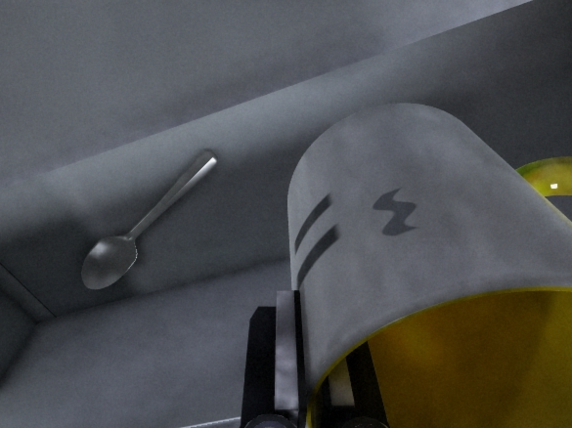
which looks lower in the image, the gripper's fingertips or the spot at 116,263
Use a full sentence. In the image, the gripper's fingertips appear lower than the spot at 116,263.
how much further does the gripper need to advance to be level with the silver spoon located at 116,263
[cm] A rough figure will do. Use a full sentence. Looking down the gripper's axis, the fingertips are behind the silver spoon located at 116,263 by 15 cm.
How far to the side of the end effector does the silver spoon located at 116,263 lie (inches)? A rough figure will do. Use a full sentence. To line the gripper up with the silver spoon located at 116,263, it needs to move 5 in to the left.
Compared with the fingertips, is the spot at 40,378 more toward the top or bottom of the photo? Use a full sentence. The spot at 40,378 is nearer the bottom of the photo than the fingertips.
